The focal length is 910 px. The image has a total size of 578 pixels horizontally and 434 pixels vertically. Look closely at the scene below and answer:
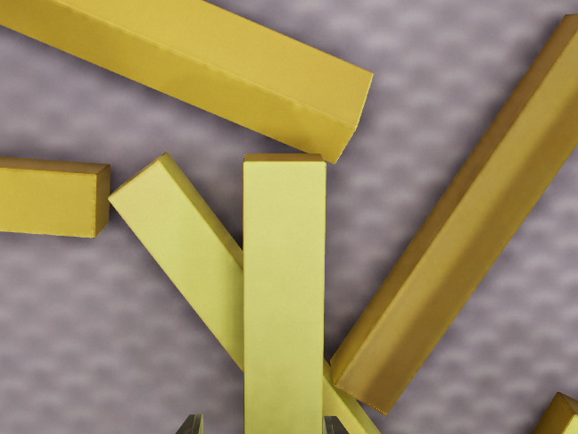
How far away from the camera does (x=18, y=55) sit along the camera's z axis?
0.217m

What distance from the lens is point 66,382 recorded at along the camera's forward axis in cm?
23.3

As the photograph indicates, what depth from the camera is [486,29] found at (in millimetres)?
218

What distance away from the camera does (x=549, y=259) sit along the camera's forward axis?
0.750 feet

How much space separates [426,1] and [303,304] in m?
0.078

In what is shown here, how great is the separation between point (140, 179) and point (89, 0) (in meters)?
0.040

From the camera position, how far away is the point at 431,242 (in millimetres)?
209

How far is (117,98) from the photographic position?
8.64 inches

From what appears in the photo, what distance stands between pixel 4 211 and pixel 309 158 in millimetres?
70

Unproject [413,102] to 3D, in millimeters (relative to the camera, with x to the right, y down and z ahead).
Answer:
(30, -27, 221)

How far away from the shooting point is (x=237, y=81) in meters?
0.197

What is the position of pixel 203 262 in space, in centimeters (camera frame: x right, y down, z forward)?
(-2.0, 1.0, 20.9)

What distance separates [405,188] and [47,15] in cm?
9.2

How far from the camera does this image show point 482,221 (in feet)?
0.682

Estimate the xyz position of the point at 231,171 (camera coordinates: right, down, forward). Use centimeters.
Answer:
(-1.4, -1.1, 22.3)

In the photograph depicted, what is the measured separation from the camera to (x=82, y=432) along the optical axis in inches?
9.27

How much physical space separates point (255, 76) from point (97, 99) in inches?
1.74

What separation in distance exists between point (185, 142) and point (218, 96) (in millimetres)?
22
